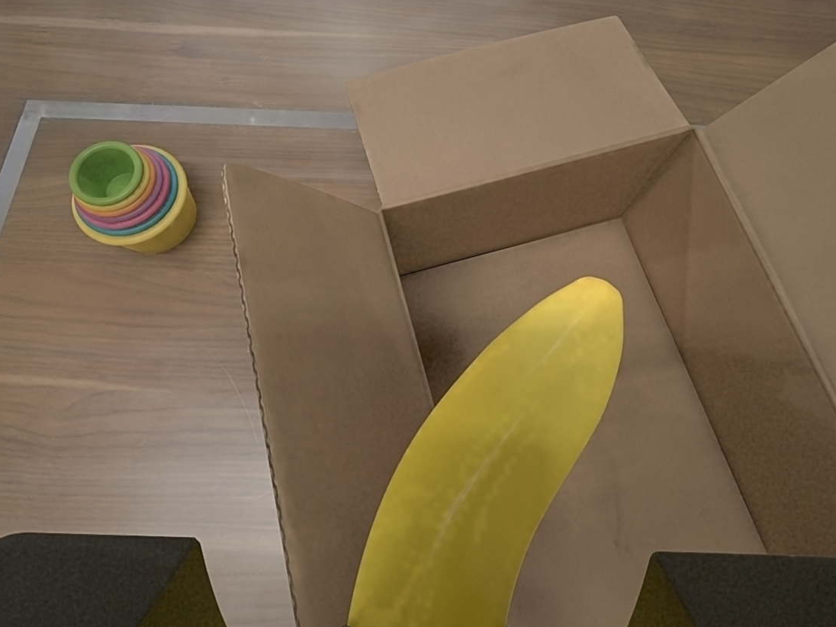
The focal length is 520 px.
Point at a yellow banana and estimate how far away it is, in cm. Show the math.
Position in the image: (490, 459)
Opposite edges: (418, 430), (556, 492)
Size in the image = sqrt((556 - 418)**2 + (492 - 430)**2) = 151 px
Physical size ~ 3.6 cm
Distance from the camera = focal length * physical size / size in the image = 520 * 3.6 / 151 = 12.4 cm
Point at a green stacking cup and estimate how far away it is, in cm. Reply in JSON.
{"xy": [121, 176], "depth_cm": 40.5}
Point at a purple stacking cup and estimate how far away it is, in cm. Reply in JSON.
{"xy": [131, 216], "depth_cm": 38.0}
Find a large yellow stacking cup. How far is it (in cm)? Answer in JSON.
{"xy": [149, 242], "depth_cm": 40.7}
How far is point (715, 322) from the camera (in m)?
0.360
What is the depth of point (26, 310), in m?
0.419
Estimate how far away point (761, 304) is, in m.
0.312
